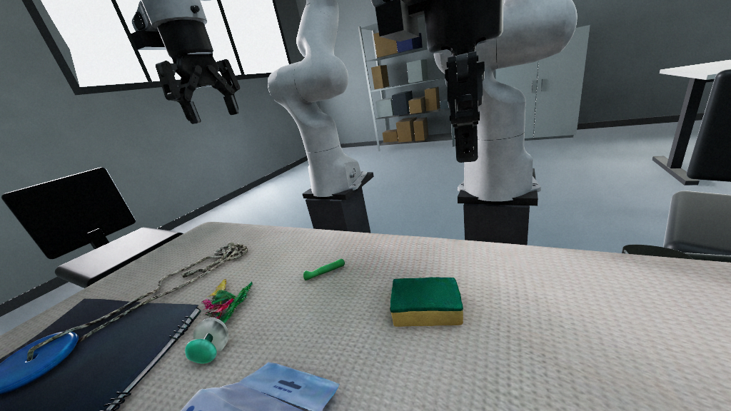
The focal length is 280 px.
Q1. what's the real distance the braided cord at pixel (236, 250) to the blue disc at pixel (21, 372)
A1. about 13.4 inches

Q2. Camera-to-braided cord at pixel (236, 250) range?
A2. about 25.2 inches

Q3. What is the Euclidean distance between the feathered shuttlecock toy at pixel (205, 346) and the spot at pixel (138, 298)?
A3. about 10.6 inches

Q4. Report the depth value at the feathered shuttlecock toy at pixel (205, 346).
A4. about 14.5 inches

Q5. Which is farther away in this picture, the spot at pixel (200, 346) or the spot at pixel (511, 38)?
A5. the spot at pixel (511, 38)

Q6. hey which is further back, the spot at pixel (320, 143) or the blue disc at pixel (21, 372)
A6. the spot at pixel (320, 143)

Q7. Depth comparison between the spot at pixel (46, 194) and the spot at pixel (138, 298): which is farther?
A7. the spot at pixel (46, 194)

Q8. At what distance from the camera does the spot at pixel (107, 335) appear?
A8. about 18.0 inches

